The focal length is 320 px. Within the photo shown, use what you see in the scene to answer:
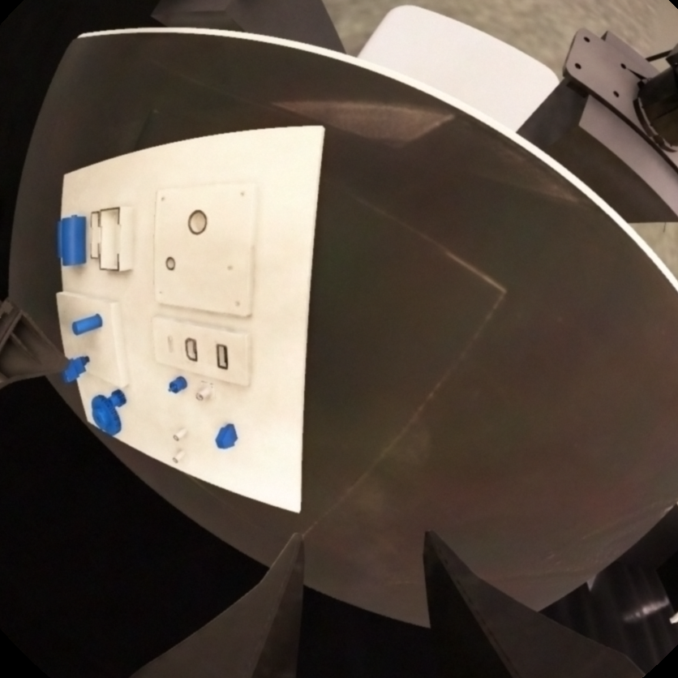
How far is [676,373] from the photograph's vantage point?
0.18 meters

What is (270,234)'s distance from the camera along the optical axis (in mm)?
239

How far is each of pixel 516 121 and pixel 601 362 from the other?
672 millimetres

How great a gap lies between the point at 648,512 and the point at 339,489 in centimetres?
42.4

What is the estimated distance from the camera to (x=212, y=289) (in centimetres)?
25.6

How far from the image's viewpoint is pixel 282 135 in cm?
21.2

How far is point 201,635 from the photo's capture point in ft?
0.13

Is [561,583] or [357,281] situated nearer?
[357,281]

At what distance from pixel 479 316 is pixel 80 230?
433mm

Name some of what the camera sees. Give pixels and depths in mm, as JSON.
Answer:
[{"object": "large blue cylinder", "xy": [78, 227], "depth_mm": 268}, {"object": "blue disc", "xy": [104, 411], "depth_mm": 354}]

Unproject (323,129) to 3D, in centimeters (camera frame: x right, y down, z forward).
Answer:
(-1.3, -16.2, 20.8)

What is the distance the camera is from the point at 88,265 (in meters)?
0.30

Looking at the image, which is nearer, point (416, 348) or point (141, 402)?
point (416, 348)

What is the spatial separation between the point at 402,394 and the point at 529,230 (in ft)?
0.55

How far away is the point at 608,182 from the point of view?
20.2cm

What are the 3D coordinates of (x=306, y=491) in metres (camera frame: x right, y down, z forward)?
(-0.036, 0.168, 0.320)

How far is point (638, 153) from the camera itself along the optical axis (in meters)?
0.15
